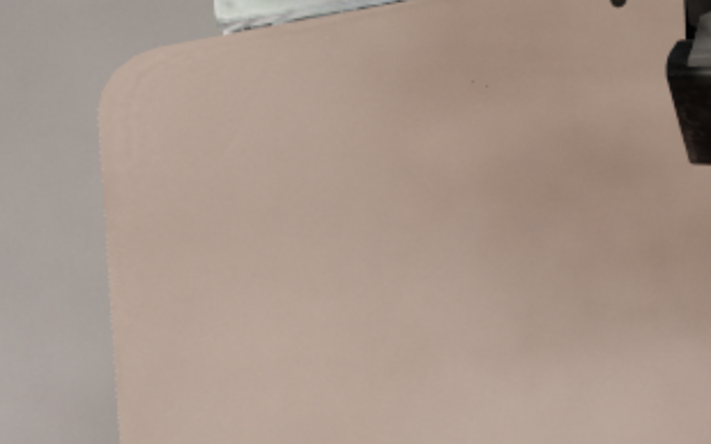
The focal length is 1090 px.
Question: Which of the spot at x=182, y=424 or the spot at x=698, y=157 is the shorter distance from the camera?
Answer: Looking at the spot at x=182, y=424 and the spot at x=698, y=157, the camera sits closer to the spot at x=698, y=157.

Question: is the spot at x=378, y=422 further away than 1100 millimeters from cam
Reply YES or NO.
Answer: NO

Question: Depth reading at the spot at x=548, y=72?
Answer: The z-distance from the camera to the spot at x=548, y=72 is 702 millimeters.

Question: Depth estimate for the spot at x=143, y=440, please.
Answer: The spot at x=143, y=440 has a depth from the camera of 616 millimeters.

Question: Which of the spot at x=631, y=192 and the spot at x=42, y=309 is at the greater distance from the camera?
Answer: Comparing how far the spot at x=631, y=192 and the spot at x=42, y=309 are from the camera, the farther is the spot at x=42, y=309.

